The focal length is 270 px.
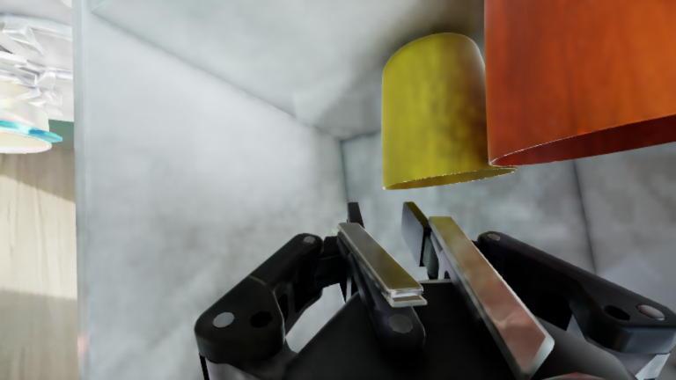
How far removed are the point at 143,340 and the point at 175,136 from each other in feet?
0.323

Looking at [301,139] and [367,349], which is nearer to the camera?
[367,349]

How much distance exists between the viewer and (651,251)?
0.172 meters

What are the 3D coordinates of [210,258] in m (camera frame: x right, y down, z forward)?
(-0.073, 0.039, 0.157)

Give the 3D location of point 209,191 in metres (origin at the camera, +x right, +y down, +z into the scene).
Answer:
(-0.076, 0.001, 0.162)

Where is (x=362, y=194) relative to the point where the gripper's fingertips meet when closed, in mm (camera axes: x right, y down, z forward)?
(5, -10, 179)

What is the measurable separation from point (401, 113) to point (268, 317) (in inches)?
4.89

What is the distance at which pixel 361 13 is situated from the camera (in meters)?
0.137

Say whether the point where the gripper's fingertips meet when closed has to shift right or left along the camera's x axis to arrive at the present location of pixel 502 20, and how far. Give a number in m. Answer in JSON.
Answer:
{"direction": "right", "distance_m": 0.032}

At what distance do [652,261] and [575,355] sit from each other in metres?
0.175

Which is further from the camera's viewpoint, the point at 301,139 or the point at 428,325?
the point at 301,139

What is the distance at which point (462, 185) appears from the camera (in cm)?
30.1

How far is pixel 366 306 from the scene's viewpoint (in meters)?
0.077

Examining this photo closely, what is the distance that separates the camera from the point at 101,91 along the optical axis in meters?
0.119

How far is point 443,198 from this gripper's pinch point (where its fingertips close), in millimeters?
168

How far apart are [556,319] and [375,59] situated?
164mm

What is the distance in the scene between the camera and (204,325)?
7.2 cm

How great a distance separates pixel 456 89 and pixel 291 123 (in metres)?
0.156

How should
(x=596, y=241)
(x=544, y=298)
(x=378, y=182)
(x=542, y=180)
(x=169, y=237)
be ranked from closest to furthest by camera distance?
(x=544, y=298)
(x=169, y=237)
(x=596, y=241)
(x=542, y=180)
(x=378, y=182)

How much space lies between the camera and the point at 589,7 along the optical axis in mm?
74

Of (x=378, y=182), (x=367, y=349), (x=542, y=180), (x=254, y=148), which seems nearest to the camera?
(x=367, y=349)

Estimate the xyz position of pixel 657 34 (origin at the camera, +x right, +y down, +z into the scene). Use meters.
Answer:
(0.076, -0.037, 0.065)

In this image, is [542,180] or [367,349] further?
[542,180]

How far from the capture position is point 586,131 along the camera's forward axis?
0.072 meters

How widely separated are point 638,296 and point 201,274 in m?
0.179

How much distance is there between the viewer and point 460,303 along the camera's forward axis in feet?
0.273

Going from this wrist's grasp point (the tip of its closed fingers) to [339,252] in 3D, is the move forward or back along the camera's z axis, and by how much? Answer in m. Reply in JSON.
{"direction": "back", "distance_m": 0.051}
